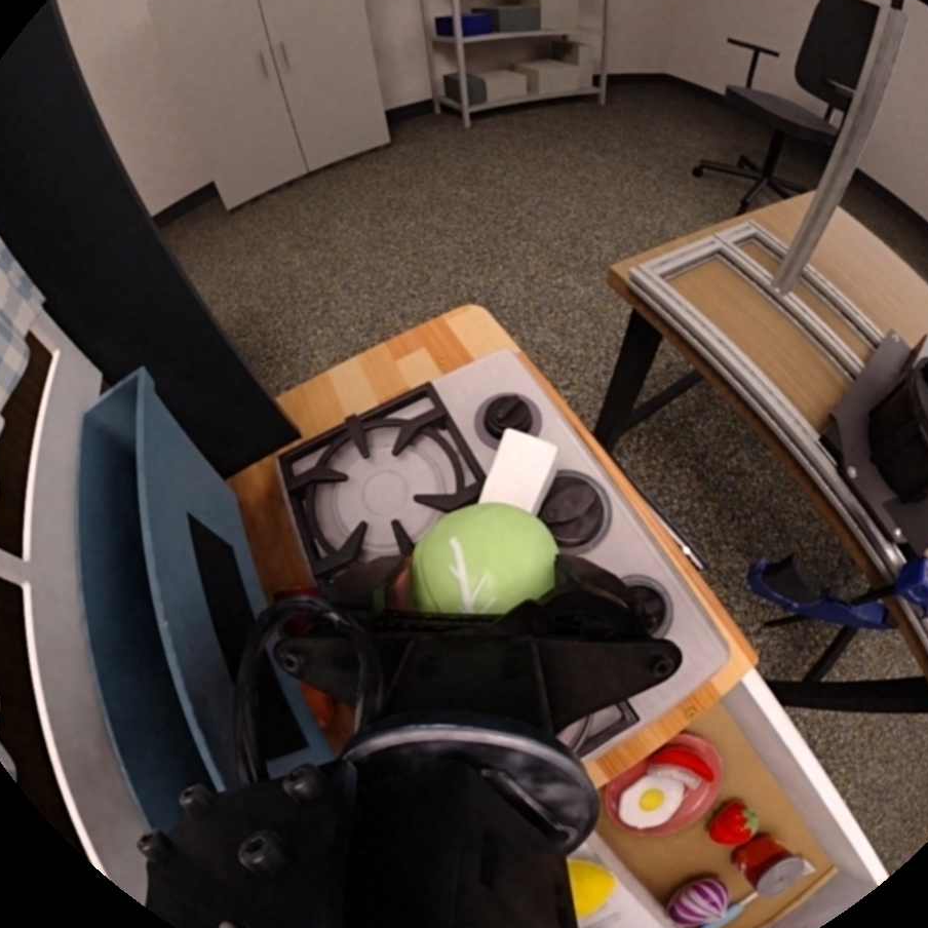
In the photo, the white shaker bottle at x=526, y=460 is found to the right of the gripper.
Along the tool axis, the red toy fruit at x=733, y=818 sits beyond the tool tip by 4.8 cm.
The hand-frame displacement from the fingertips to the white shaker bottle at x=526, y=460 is 2.2 cm right, 4.2 cm up and 9.2 cm forward.
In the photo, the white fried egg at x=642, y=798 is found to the right of the gripper.
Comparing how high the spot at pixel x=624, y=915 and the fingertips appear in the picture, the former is lower.
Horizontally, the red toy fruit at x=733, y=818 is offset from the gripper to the right.
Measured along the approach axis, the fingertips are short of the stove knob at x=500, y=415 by 13.4 cm.
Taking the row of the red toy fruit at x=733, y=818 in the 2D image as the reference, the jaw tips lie above it.
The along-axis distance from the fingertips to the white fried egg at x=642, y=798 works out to 8.3 cm.
